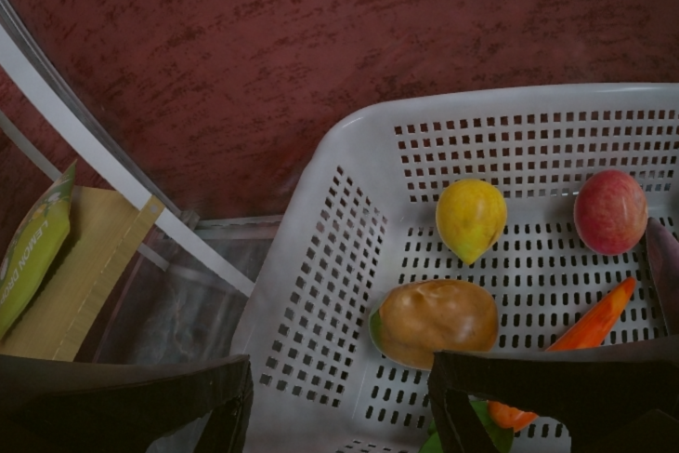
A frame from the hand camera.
What lateral correction lines the TCP up with the spot at pixel <615, 96>?
1: 0.202 meters to the left 2: 0.202 meters to the right
Answer:
2
how far away is the red apple from the camera in this shot
1: 0.334 meters 2: 0.162 meters 3: 0.687 meters 4: 1.415 meters
Answer:
2
What is the distance that the fingertips are from the orange carrot at pixel <591, 328>?
1: 0.094 meters 2: 0.178 meters 3: 0.336 meters 4: 0.050 meters
Answer:
2
Suppose you drive the end effector forward by 0.3 meters. Would you still come up short of the yellow fruit at pixel <476, 208>?
1: Yes 2: No
Answer:
2
